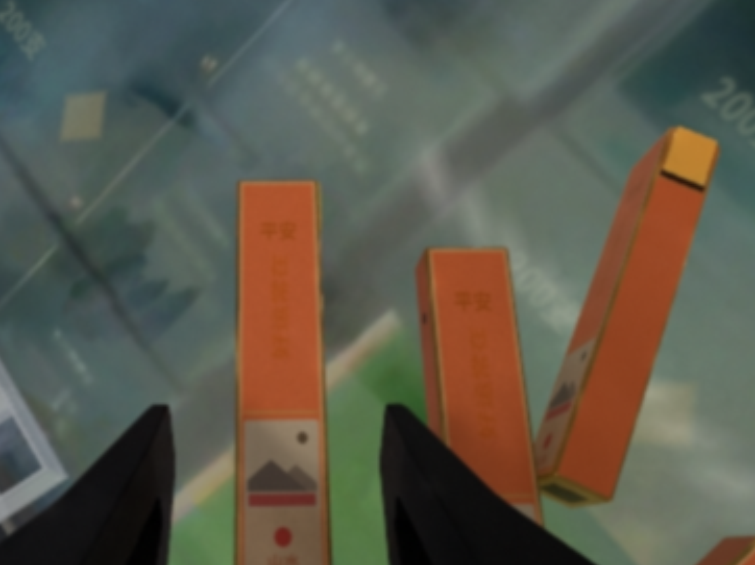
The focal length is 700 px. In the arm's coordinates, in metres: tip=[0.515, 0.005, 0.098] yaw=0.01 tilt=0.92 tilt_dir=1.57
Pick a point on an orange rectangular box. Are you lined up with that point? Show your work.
Orange rectangular box: at (270, 445)
Spot straight below the gripper: (276, 445)
Gap right in the image ≈ -0.001 m
Gap up in the image ≈ 0.000 m
Image right, in the arm's axes = (cos(yaw), sin(yaw)) = (cos(0.01), sin(0.01)) = (1.000, 0.010)
Image up, in the arm's axes = (-sin(yaw), cos(yaw)) = (-0.010, 1.000)
Move = gap right * image right + gap up * image up = -0.001 * (1.000, 0.010) + 0.000 * (-0.010, 1.000) = (-0.001, 0.000) m
Goal = tip + move = (0.515, 0.005) + (-0.001, 0.000) = (0.514, 0.005) m
Length of the move = sqrt((-0.001)^2 + 0.000^2) = 0.001 m
Lined up (within 0.02 m)? 0.001 < 0.02, so yes
